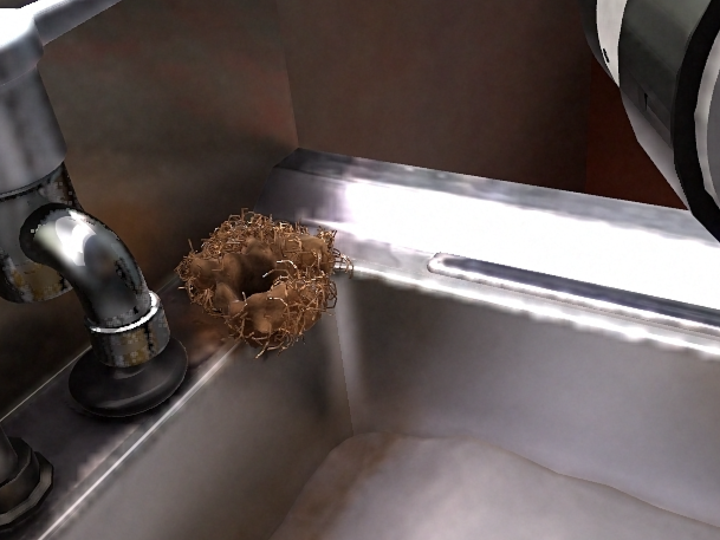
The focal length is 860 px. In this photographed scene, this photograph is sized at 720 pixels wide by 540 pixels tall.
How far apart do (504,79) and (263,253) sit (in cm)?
56.1

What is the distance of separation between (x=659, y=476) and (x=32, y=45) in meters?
0.316

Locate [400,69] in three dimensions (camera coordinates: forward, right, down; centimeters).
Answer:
(66.3, 3.1, -15.6)

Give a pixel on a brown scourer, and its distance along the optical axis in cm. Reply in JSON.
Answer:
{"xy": [285, 295], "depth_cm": 34.1}

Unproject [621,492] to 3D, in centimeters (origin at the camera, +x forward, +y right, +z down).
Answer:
(38.8, 11.9, 10.1)

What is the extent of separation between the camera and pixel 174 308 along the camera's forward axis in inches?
15.21

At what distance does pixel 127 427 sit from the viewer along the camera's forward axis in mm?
324

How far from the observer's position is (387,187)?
16.95 inches

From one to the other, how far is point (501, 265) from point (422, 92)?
0.355 m

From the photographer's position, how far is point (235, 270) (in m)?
0.360

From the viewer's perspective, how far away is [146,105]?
371mm

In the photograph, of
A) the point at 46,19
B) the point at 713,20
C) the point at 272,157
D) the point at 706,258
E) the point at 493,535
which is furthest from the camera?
the point at 272,157

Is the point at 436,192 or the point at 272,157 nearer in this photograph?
the point at 436,192

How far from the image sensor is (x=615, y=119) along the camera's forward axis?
114.8 centimetres

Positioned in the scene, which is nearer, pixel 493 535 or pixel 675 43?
pixel 675 43

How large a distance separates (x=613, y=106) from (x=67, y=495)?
0.994 metres

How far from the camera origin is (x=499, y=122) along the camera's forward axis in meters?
0.873

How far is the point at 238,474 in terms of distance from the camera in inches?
14.83
